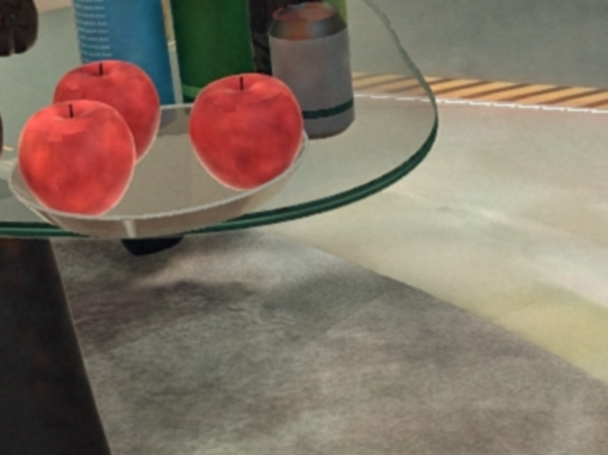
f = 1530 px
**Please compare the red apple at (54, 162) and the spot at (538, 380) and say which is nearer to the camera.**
The red apple at (54, 162)

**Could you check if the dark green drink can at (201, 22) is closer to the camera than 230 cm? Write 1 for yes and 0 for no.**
1

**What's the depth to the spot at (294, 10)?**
~112.2 cm

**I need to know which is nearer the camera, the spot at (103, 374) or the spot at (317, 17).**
The spot at (317, 17)

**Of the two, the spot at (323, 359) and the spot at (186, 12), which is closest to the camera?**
The spot at (186, 12)

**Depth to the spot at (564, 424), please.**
~145.9 cm

